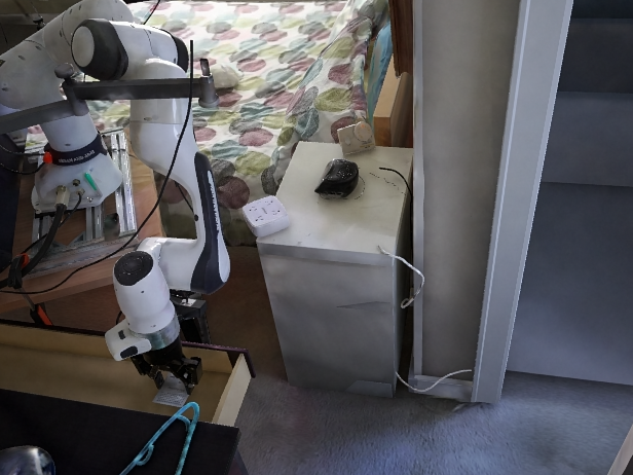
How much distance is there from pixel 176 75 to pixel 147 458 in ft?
2.176

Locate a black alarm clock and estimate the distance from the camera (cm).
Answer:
[342,185], 163.7 cm

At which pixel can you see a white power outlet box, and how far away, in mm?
(273, 213), 1582 mm

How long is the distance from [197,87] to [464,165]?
658mm

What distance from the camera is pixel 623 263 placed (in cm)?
224.5

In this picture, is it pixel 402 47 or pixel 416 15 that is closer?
pixel 416 15

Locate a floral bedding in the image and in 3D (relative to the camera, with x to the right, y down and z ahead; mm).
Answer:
(325, 107), at (30, -437, 2033)

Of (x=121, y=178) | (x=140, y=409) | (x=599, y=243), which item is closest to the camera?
(x=140, y=409)

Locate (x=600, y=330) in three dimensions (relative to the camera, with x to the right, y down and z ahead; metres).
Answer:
(0.979, 0.320, 2.045)

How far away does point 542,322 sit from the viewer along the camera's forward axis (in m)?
2.098

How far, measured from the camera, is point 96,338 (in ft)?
4.409

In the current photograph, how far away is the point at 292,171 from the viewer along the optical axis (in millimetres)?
1776

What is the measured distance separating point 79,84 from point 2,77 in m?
0.414

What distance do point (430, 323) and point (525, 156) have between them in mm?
648

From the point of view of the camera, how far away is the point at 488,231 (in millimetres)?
1437

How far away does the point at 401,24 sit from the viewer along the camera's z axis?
4.001 ft

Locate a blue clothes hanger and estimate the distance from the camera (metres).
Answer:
(183, 455), 1.045 metres

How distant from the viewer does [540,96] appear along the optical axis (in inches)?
45.00

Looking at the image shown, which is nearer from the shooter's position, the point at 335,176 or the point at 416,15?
the point at 416,15

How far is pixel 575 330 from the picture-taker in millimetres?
2057

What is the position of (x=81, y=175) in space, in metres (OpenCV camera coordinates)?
(-0.559, -0.149, 1.469)
